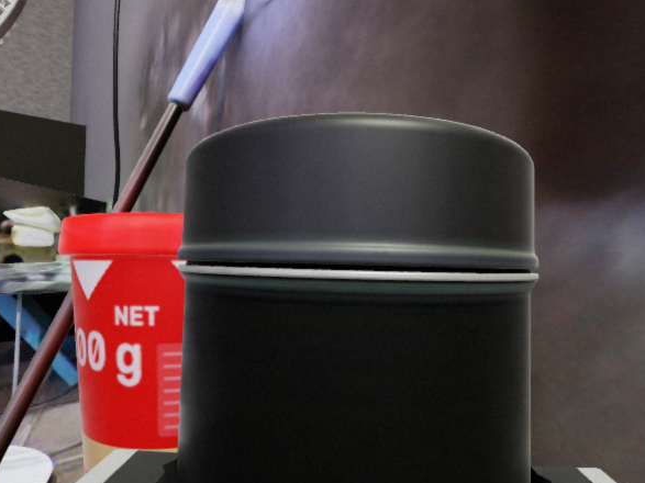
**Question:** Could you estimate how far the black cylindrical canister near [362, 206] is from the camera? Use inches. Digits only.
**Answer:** 2.3

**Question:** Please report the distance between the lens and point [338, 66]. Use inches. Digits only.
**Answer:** 11.2

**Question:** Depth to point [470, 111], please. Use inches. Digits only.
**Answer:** 7.5

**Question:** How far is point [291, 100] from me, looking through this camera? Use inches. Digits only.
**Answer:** 13.2

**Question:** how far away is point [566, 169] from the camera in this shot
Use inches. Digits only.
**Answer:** 6.0

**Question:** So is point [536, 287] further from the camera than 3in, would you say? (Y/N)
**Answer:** Y.

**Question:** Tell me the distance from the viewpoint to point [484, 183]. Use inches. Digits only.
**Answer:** 2.4

